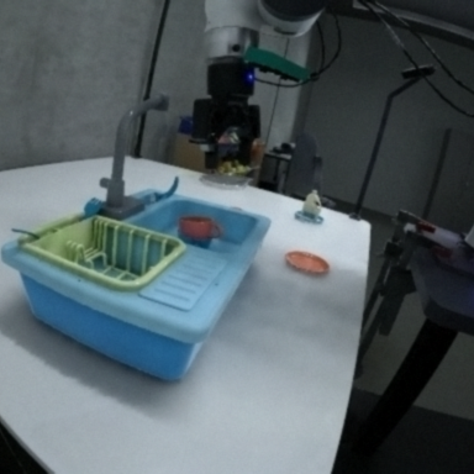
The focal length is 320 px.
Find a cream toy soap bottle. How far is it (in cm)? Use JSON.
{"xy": [307, 212], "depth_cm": 99.1}
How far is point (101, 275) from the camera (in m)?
0.280
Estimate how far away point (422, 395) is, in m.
1.254
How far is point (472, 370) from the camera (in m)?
1.442
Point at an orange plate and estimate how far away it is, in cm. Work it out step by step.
Location: (305, 259)
Edge pixels: (285, 254), (328, 269)
Apparent span = √((328 − 285)² + (269 − 254)²) = 46 px
Real span ≈ 9.8 cm
Distance from the camera = focal length × real span / apparent span = 320 × 9.8 / 46 = 68.2 cm
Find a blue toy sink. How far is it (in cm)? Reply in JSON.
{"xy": [188, 289], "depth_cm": 30.4}
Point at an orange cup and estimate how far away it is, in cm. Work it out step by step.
Location: (193, 231)
Edge pixels: (179, 227), (221, 227)
Apparent span = 221 − 179 = 42 px
Real span ≈ 6.6 cm
Distance from the camera = focal length × real span / apparent span = 320 × 6.6 / 42 = 50.3 cm
